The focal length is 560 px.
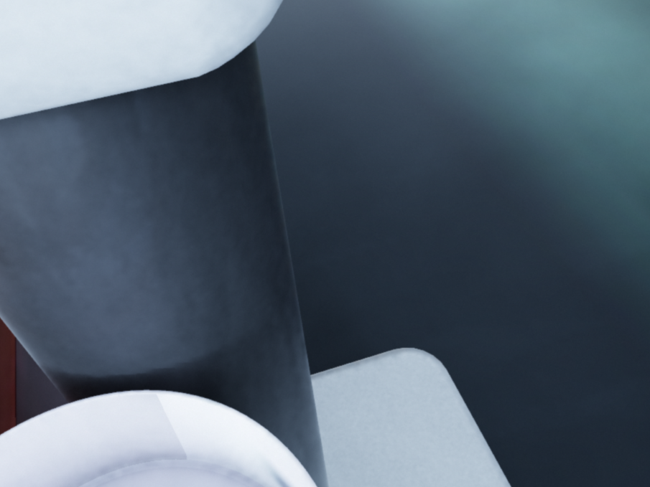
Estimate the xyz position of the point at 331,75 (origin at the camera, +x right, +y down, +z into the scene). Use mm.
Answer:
(22, -582, 1952)

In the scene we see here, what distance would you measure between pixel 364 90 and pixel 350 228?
66.9 cm

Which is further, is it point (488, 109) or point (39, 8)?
point (488, 109)

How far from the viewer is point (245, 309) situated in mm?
224

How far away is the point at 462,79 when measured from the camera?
6.146ft

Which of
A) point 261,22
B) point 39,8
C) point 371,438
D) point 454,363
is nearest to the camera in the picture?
point 39,8

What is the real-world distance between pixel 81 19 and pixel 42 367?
17.7cm

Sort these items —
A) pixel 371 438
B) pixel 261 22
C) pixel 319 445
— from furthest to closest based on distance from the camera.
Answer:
pixel 371 438, pixel 319 445, pixel 261 22

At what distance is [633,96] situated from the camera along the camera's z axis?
5.677 feet

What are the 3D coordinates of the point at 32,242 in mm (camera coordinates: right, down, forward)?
(-86, 0, 164)

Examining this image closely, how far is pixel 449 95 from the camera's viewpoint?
180.6cm

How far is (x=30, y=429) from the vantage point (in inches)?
8.00

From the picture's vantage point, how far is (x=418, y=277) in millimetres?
1269

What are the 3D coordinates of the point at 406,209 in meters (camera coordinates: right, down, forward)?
(0.209, -0.088, 1.435)

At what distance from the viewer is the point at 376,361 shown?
80.6cm

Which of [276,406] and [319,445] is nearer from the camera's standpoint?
[276,406]

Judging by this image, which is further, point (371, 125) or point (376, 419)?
point (371, 125)

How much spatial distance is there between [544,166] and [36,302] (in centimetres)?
151.7

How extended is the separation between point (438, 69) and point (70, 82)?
195.1cm

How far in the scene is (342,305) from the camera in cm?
122.4

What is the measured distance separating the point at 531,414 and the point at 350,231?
59.7 cm

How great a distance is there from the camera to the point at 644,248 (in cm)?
128.4

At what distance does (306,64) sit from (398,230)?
922 mm
